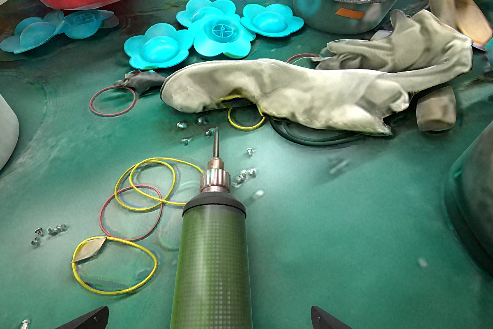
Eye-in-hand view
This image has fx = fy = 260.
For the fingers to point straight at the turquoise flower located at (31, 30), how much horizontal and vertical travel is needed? Roughly 0.215 metres left and 0.205 metres up.
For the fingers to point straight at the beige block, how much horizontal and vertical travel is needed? Roughly 0.176 metres right and 0.099 metres up.
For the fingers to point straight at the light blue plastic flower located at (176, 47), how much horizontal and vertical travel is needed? Roughly 0.055 metres left and 0.185 metres up.
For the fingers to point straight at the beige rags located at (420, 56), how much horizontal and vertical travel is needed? Roughly 0.178 metres right and 0.156 metres up.
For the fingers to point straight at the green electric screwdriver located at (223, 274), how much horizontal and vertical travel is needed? Roughly 0.003 metres right and 0.003 metres up.
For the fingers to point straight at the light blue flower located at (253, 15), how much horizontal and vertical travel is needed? Roughly 0.033 metres right and 0.245 metres up.
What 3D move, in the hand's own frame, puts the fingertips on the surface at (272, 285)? You'd move 0.032 metres right, 0.018 metres down and 0.059 metres forward.
